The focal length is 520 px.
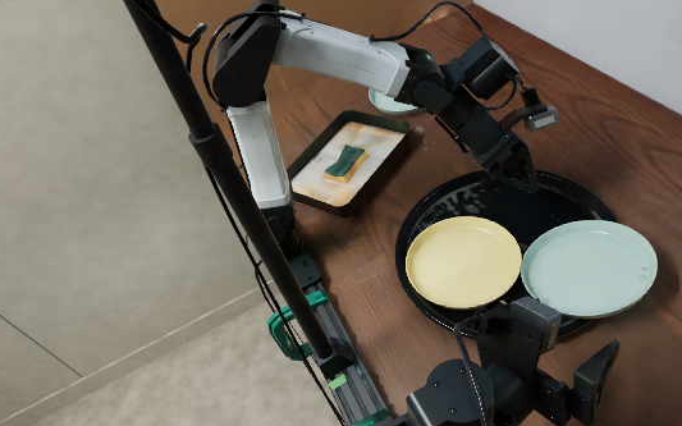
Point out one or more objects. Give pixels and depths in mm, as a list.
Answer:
- mint green plate [578, 284]: 767 mm
- rectangular baking tray [387, 137]: 1134 mm
- yellow plate [475, 257]: 865 mm

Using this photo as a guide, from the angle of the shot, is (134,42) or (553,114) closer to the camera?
(553,114)

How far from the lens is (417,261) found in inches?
35.07

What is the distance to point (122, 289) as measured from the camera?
1.61 metres

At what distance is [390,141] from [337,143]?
123 millimetres

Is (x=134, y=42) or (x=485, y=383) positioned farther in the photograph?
(x=134, y=42)

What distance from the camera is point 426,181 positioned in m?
1.03

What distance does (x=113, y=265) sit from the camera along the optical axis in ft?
5.07

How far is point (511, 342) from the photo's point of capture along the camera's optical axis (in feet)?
1.62

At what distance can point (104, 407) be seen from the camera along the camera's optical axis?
1.76 metres

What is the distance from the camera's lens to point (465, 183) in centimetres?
97.6

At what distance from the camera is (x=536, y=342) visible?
18.45 inches

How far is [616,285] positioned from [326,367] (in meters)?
0.43

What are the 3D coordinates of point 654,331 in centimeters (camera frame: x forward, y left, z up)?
(71.1, -43.2, -16.4)

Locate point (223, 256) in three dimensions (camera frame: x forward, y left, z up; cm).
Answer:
(169.0, 37.6, -13.9)

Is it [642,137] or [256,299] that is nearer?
[642,137]

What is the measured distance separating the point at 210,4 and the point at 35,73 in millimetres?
410

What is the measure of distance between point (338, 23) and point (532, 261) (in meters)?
0.82
